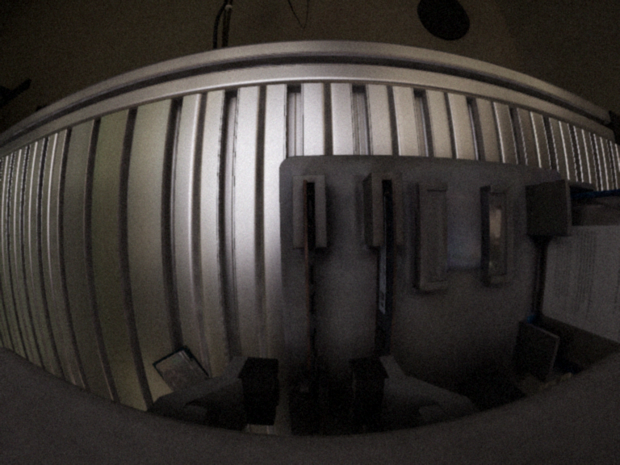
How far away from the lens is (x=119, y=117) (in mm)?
154

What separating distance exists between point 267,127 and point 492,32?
1596 millimetres

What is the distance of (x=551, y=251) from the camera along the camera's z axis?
0.125 metres

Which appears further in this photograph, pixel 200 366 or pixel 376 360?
pixel 200 366

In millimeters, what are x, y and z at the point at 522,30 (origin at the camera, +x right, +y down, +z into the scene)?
(1113, -1058, 804)

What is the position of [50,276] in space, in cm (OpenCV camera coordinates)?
(-23.0, 3.9, 15.8)

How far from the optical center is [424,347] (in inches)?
5.64

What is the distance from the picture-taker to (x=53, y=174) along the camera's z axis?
0.156 m

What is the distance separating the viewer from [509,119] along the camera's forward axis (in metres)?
0.147

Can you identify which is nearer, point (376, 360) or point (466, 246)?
point (376, 360)

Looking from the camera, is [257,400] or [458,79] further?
[458,79]

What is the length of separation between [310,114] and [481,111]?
0.393 feet

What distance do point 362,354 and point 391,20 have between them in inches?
53.05

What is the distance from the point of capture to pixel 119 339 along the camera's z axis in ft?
0.512

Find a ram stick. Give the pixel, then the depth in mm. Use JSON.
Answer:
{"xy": [311, 366], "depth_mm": 116}

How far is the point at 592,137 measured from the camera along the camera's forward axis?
0.146m

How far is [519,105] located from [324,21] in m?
1.153

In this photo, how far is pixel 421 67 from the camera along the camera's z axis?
0.160 m
